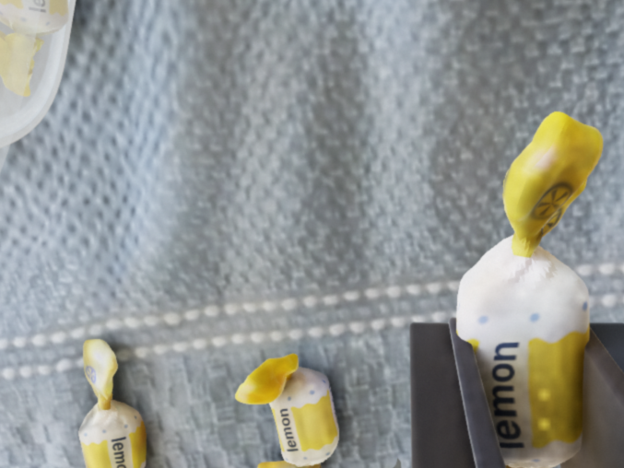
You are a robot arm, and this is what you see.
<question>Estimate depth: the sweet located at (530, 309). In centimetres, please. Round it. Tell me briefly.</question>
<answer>The estimated depth of the sweet located at (530, 309) from the camera is 6 centimetres.</answer>
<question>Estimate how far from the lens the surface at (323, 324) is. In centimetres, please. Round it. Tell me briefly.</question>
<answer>In this image, the depth of the surface at (323, 324) is roughly 15 centimetres.</answer>
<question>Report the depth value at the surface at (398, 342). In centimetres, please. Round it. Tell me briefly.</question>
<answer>Measured from the camera, the surface at (398, 342) is 15 centimetres away.</answer>
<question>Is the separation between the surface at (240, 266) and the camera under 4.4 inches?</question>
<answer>No</answer>
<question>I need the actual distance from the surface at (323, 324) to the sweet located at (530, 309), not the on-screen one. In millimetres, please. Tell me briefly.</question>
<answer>The straight-line distance between the surface at (323, 324) and the sweet located at (530, 309) is 99 millimetres.</answer>
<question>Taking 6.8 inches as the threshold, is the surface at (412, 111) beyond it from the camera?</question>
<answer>No</answer>
